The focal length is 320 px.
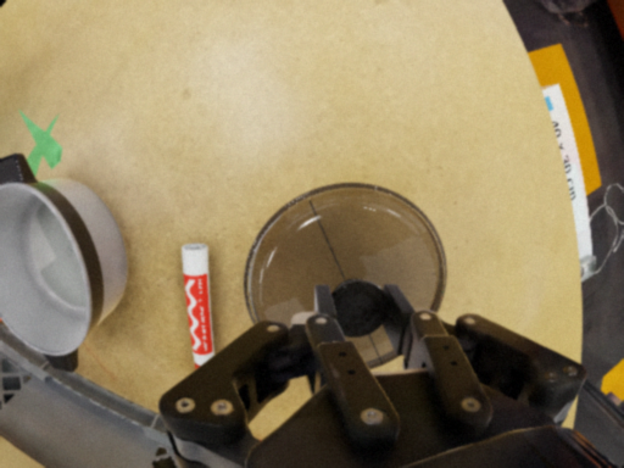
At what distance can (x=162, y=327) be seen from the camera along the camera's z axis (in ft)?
0.755

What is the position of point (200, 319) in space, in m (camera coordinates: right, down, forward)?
(-0.078, 0.060, 0.210)

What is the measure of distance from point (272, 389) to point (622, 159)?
65.22 inches

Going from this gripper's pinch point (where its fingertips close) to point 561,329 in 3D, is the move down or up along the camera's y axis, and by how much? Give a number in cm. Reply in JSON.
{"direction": "down", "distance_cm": 6.1}

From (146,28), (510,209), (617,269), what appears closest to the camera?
(146,28)

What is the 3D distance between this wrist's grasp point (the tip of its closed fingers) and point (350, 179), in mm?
82

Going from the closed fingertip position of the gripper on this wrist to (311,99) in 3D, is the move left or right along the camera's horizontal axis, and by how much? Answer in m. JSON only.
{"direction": "left", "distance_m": 0.023}

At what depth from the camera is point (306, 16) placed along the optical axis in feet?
0.595

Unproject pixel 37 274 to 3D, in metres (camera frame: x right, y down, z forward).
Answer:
(-0.244, 0.036, 0.212)

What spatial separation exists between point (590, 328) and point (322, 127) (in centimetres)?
172.4

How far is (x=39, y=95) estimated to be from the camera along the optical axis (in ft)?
0.597

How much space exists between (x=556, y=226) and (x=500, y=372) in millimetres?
194

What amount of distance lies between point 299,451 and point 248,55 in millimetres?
212

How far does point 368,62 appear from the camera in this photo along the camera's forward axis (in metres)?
0.190

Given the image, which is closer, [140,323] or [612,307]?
[140,323]

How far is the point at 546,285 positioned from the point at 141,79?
36.8cm

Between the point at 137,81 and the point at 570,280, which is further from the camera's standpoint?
the point at 570,280

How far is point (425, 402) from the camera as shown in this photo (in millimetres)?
77

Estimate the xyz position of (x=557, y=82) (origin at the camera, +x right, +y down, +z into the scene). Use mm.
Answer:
(910, -562, 857)

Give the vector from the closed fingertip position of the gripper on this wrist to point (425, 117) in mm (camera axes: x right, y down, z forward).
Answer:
(54, -114, 32)

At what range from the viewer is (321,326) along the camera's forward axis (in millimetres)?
116

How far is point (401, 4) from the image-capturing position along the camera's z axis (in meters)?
0.180

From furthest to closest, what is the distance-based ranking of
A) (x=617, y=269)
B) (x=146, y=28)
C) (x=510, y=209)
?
(x=617, y=269) > (x=510, y=209) > (x=146, y=28)

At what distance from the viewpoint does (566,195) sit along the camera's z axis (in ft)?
0.706

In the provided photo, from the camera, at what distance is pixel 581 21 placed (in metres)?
0.788

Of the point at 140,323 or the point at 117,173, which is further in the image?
the point at 140,323

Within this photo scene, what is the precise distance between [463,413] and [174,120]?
8.66 inches
